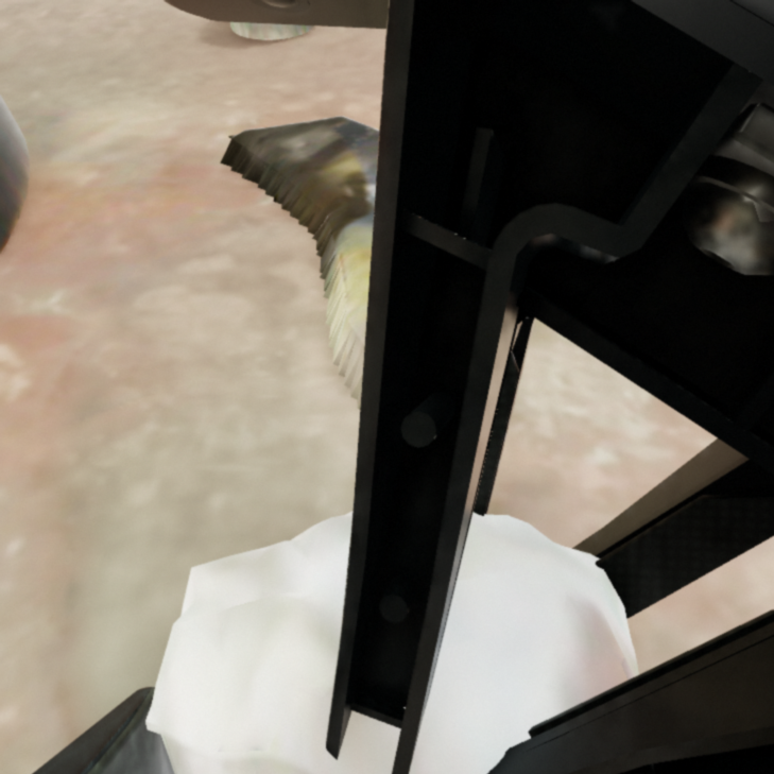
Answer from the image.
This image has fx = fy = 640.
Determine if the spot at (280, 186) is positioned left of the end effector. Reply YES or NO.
YES
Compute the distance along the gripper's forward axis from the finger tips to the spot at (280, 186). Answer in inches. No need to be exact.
roughly 11 inches
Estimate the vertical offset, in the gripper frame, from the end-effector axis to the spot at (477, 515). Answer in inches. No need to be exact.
up 1 inch
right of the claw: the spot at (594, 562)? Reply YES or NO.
YES
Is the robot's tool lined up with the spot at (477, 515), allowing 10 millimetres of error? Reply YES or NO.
NO
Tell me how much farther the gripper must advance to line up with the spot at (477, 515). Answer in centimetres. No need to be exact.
roughly 2 centimetres
